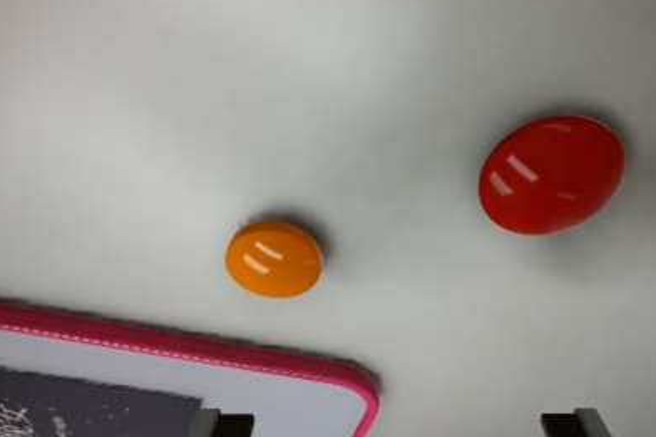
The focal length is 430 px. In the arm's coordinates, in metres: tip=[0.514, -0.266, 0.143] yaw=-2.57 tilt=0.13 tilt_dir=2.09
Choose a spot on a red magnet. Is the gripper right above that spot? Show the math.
Red magnet: at (553, 185)
Where the gripper would land: (388, 265)
Offset right in the picture ≈ 0.042 m
Offset up in the picture ≈ 0.040 m
Picture right, in the arm's axes = (cos(yaw), sin(yaw)) = (cos(-2.57), sin(-2.57)) = (-0.841, -0.541)
Picture up, in the arm's axes = (-sin(yaw), cos(yaw)) = (0.541, -0.841)
Move = offset right × picture right + offset up × picture up = 0.042 × (-0.841, -0.541) + 0.040 × (0.541, -0.841) = (-0.014, -0.056) m
Target = tip + move = (0.514, -0.266) + (-0.014, -0.056) = (0.500, -0.322) m
Length of the move = √((-0.014)² + (-0.056)²) = 0.058 m
Lined up (within 0.02 m)? 0.058 ≥ 0.02, so no
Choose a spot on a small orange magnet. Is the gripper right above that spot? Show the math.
Small orange magnet: at (280, 245)
Where the gripper would land: (388, 265)
Offset right in the picture ≈ -0.033 m
Offset up in the picture ≈ 0.017 m
Picture right, in the arm's axes = (cos(yaw), sin(yaw)) = (cos(-2.57), sin(-2.57)) = (-0.841, -0.541)
Picture up, in the arm's axes = (-sin(yaw), cos(yaw)) = (0.541, -0.841)
Move = offset right × picture right + offset up × picture up = -0.033 × (-0.841, -0.541) + 0.017 × (0.541, -0.841) = (0.037, 0.004) m
Target = tip + move = (0.514, -0.266) + (0.037, 0.004) = (0.551, -0.262) m
Length of the move = √(0.037² + 0.004²) = 0.037 m
Lined up (within 0.02 m)? 0.037 ≥ 0.02, so no
